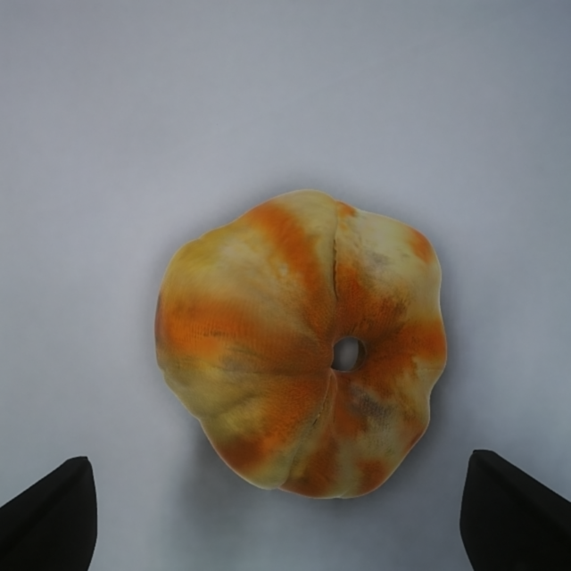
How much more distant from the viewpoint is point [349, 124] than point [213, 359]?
0.05 m

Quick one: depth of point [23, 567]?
0.08 m

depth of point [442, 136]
0.19 m

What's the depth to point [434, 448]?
0.20 m

